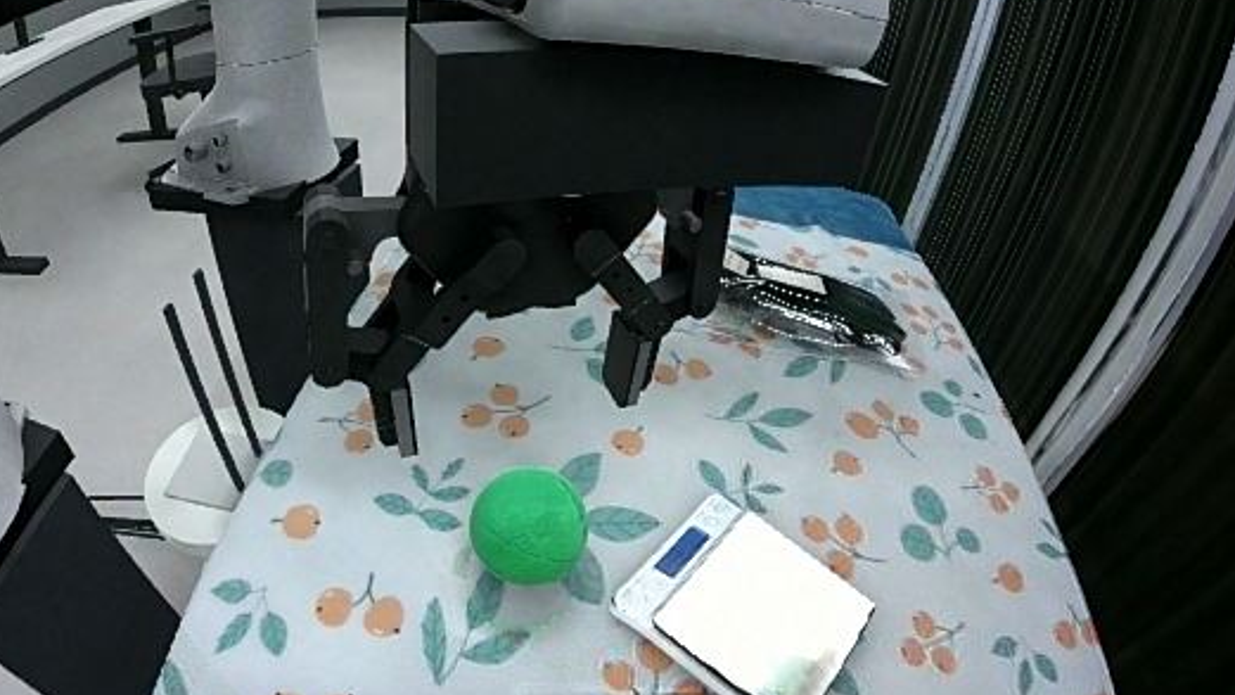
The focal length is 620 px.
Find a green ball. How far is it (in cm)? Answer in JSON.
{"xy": [508, 525], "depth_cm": 29.2}
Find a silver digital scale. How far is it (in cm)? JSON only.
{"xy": [736, 608], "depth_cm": 31.7}
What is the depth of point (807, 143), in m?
0.110
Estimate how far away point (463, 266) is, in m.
0.174
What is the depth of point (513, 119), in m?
0.085
